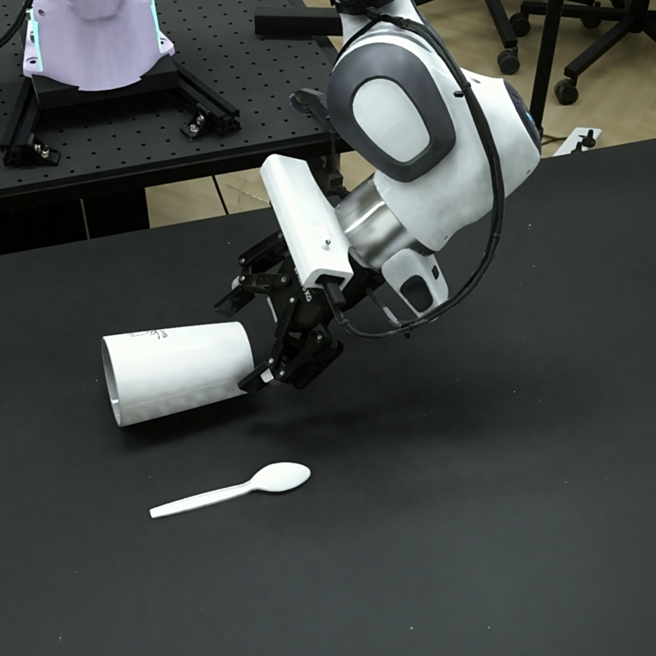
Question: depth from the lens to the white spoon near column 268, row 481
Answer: About 917 millimeters.

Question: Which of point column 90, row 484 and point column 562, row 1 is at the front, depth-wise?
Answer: Point column 90, row 484.

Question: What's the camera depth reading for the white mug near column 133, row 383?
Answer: About 922 millimeters.

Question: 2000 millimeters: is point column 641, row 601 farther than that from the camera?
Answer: No.

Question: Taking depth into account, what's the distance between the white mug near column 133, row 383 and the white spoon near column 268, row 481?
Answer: About 148 millimeters.

